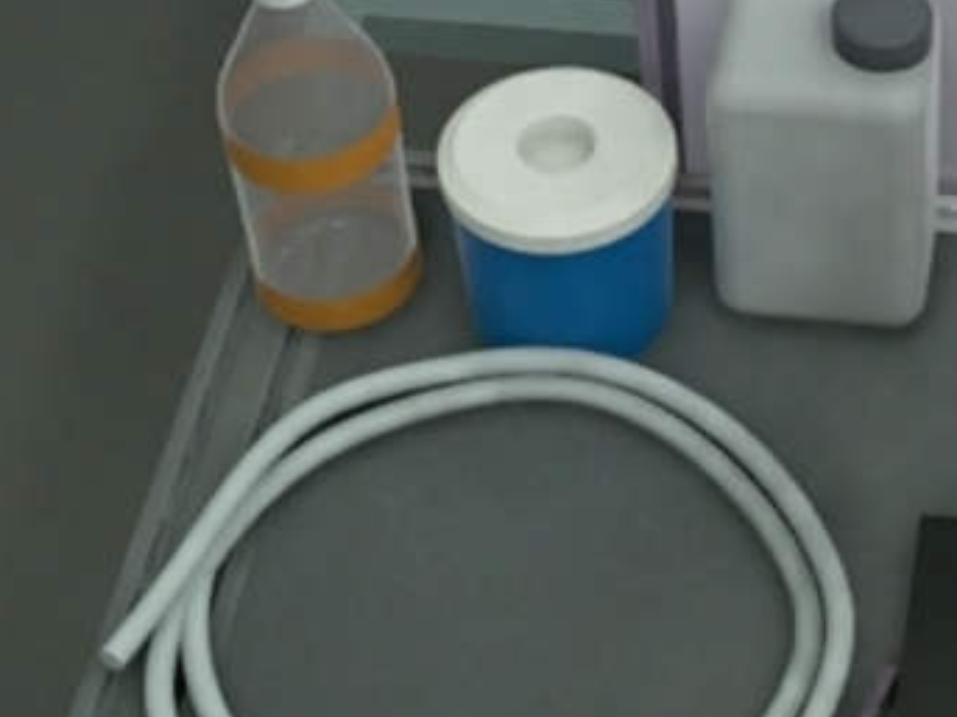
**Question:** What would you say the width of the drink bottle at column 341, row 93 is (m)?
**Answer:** 0.08

